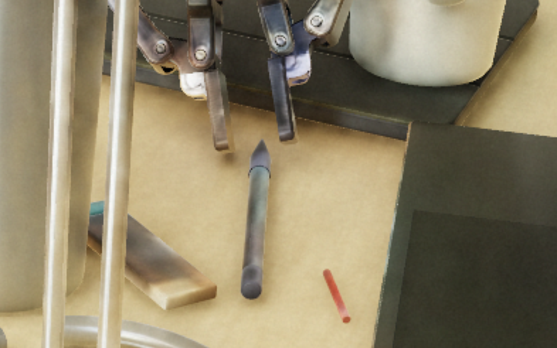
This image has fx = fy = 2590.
Could you work out the distance between the dark pen @ (257,201) and the metal paper towel holder @ (61,326)? Roughly 193 mm in a straight line.
From this vantage point, how far off is the metal paper towel holder @ (61,326)? It's 970 mm away.
What's the camera depth reading for the spot at pixel (284,74)? Around 1187 mm.
Checking: how far is the spot at pixel (209,304) from the spot at pixel (391,277)? It comes to 77 mm.
